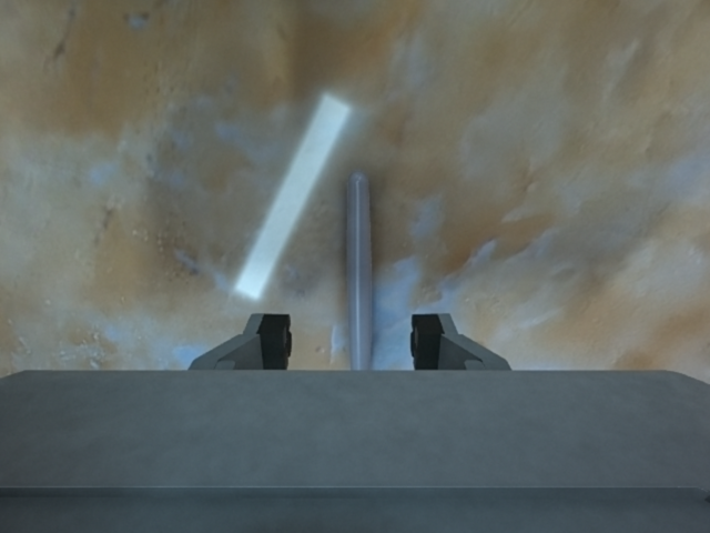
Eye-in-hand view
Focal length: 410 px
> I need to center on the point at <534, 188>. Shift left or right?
Right, that's it.
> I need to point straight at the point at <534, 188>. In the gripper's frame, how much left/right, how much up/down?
The sideways and vertical offset from the gripper's axis to the point at <534, 188> is 7.5 cm to the right and 5.1 cm up.
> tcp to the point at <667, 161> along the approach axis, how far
I'd say 2.5 cm.
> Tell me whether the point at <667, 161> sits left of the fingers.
No
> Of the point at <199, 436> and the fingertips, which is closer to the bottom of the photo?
The point at <199, 436> is closer to the bottom edge than the fingertips.
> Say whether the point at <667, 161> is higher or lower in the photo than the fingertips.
In the photo, the point at <667, 161> appears higher than the fingertips.
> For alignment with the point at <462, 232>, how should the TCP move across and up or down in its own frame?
The offset is 4.8 cm to the right and 3.2 cm up.
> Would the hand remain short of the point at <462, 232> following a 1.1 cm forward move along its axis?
Yes
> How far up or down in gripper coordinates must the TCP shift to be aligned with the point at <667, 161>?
For the arm to point straight at the point at <667, 161>, its up/down shift in the gripper frame is 6.1 cm up.
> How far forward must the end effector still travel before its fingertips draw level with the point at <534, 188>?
Approximately 2.5 cm.
